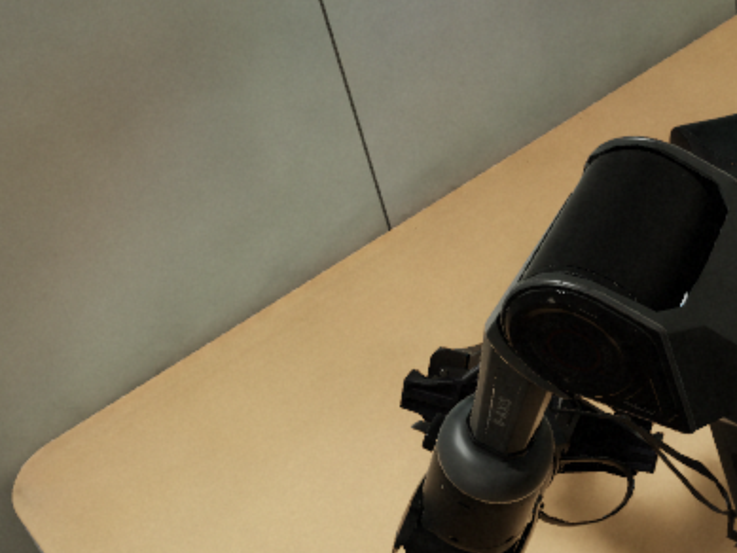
pixel (141, 332) z-depth (meters) ... 1.24
point-to-point distance pixel (131, 356)–pixel (482, 16) (meters) ... 0.40
pixel (567, 326) or pixel (226, 353) farther away ... pixel (226, 353)
pixel (131, 356) distance from viewpoint (meters) ... 1.24
camera range to pixel (446, 216) (meters) ... 1.32
real distance pixel (446, 216) to pixel (226, 353) (meters) ... 0.22
pixel (482, 16) distance from viewpoint (meters) ... 1.27
pixel (154, 141) depth from viewpoint (meters) ... 1.16
